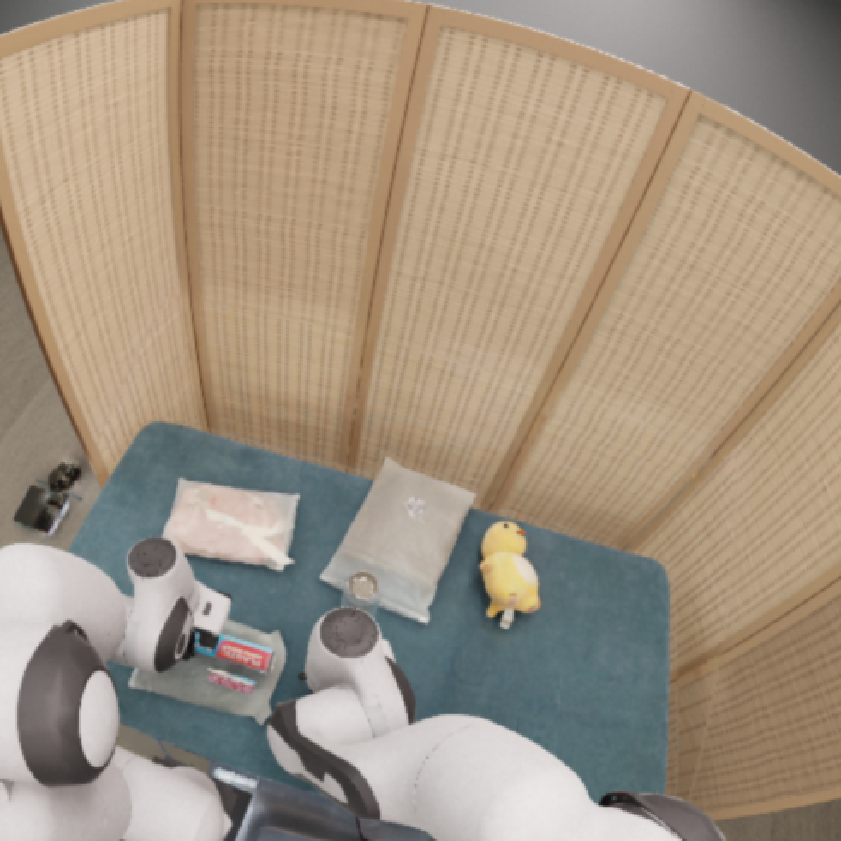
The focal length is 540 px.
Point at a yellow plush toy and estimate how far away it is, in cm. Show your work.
Position in the image: (518, 588)
Edge pixels: (483, 577), (534, 570)
Size in pixels = sqrt((534 - 483)^2 + (577 - 570)^2) = 51 px
Real size: about 10.8 cm
Distance = focal length * real size / size in pixels = 540 * 10.8 / 51 = 114.4 cm
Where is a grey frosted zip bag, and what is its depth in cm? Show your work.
Position in the image: (418, 521)
Edge pixels: (354, 520), (448, 558)
Size in pixels = sqrt((448 - 354)^2 + (558 - 520)^2) = 101 px
Real size: about 22.0 cm
Distance = focal length * real size / size in pixels = 540 * 22.0 / 101 = 117.6 cm
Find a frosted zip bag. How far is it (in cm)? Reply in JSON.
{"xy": [202, 521], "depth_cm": 109.2}
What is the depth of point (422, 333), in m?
1.287
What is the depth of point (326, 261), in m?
1.162
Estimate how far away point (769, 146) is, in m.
0.701
